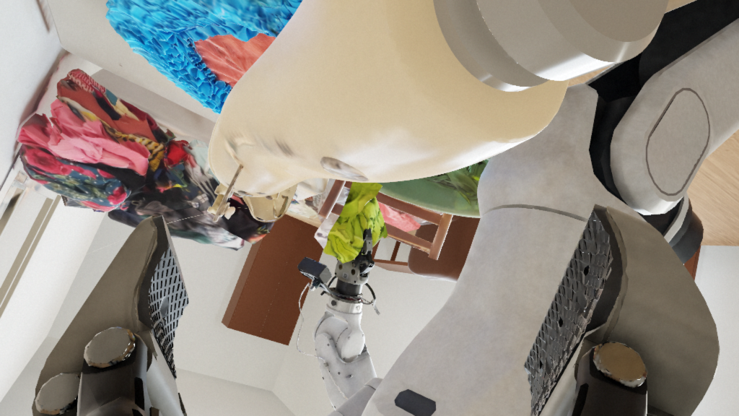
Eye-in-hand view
the spot at pixel (540, 48) along-axis offset from the gripper tips = 53 millimetres.
side shift to align with the spot at pixel (569, 26) = Right by 57 millimetres.
forward distance from the jaw tips along the approach axis to the spot at pixel (569, 26) = 48 millimetres.
end effector tip to the spot at pixel (579, 42) distance = 84 millimetres.
